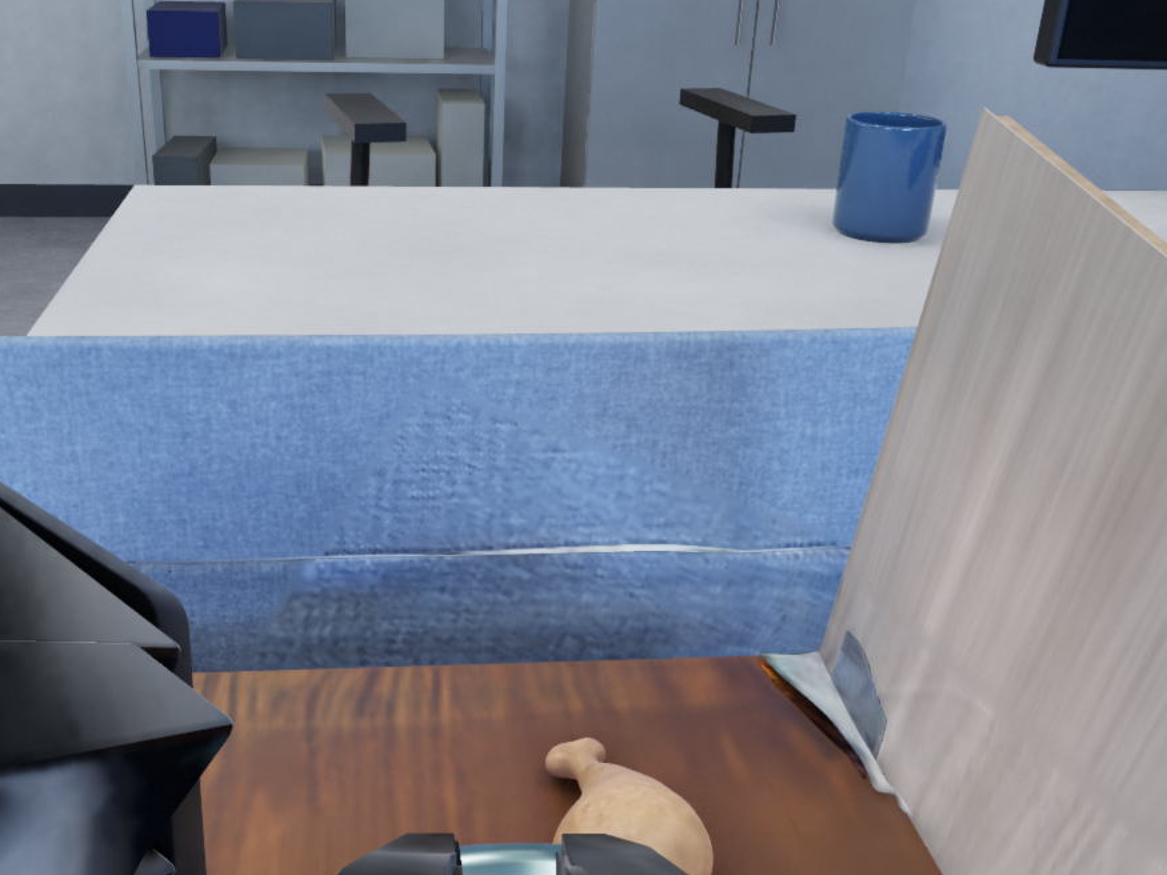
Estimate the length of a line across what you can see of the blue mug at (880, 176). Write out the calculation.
Real size ≈ 7.8 cm
Edge pixels: (838, 170), (936, 184)
Size in the image = √((936 - 838)² + (184 - 170)²) = 99 px
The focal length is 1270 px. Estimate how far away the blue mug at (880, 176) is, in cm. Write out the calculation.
Distance from the camera = focal length · real size / size in the image = 1270 · 7.8 / 99 = 100.1 cm
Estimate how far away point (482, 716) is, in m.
0.472
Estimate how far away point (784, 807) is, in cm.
43.0
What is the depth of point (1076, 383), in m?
0.323
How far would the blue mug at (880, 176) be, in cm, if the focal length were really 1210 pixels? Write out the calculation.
Distance from the camera = focal length · real size / size in the image = 1210 · 7.8 / 99 = 95.3 cm
